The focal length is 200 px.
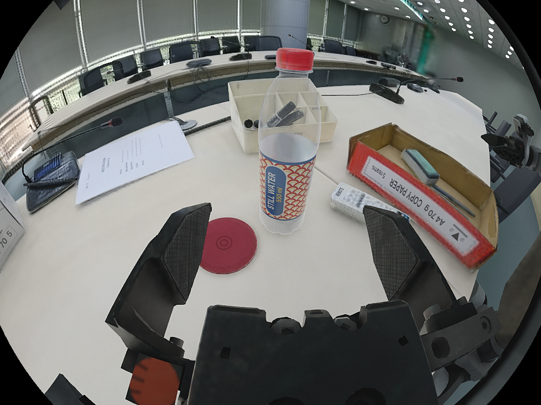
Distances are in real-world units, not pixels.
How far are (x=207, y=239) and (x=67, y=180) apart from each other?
0.42 m

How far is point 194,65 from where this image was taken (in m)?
1.27

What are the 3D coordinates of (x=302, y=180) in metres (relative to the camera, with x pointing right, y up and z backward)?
(0.034, 0.023, -0.213)

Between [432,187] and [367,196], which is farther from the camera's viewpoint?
[432,187]

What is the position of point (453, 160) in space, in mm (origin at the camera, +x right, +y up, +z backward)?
(440, 101, -347)

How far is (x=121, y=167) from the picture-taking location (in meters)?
0.37

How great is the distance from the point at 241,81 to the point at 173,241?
0.48 meters

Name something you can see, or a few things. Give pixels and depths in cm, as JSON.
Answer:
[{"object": "green whiteboard eraser", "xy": [420, 165], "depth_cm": 36.9}, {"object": "conference microphone", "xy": [72, 168], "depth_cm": 34.4}, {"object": "white paper sheet", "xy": [107, 167], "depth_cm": 36.1}, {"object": "clear water bottle", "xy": [288, 111], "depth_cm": 15.9}]

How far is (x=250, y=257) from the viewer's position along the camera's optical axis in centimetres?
25.3

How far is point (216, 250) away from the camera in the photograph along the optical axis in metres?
0.26

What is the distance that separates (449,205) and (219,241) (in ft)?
1.17

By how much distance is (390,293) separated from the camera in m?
0.07

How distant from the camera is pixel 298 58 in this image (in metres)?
0.13

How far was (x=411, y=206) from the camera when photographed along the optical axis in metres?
0.30

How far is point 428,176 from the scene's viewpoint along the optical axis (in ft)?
1.14

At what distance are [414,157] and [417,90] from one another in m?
1.48

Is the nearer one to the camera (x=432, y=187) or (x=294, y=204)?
(x=294, y=204)

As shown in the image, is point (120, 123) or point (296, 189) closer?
point (296, 189)
